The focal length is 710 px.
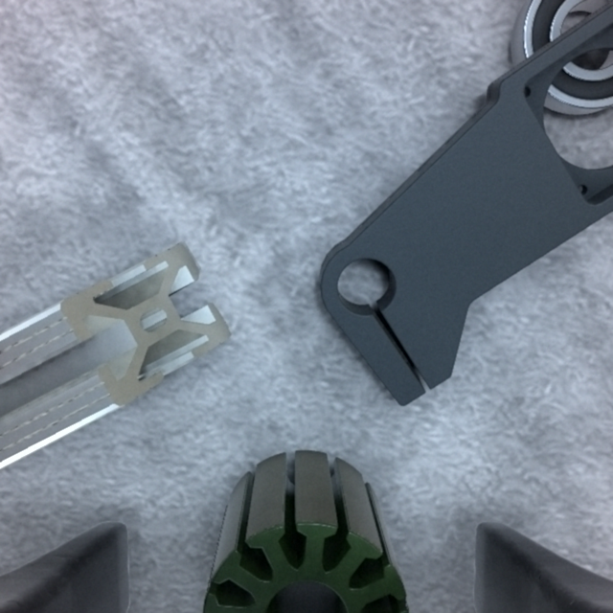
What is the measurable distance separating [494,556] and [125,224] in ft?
0.360

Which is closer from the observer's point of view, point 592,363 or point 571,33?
point 571,33

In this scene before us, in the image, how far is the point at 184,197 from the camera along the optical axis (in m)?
0.167

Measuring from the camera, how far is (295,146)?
0.550 feet

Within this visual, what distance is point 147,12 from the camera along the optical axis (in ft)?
0.533

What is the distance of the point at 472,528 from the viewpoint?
0.591 ft

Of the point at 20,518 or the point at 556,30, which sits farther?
the point at 20,518

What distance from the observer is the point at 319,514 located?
0.452ft

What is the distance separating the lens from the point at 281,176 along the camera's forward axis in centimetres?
16.8

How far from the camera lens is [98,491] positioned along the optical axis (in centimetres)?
17.7

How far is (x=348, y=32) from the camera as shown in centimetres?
16.4

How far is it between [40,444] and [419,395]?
0.083 metres

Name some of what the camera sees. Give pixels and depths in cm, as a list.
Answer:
- dark grey bracket plate (515, 204): 15.3 cm

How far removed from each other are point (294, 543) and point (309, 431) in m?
0.035

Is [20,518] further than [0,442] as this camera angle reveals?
Yes

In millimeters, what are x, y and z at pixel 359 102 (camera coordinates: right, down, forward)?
(12, -48, 167)

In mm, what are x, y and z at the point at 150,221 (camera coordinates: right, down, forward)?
(-37, -20, 168)

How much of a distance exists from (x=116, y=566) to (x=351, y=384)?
0.220 ft
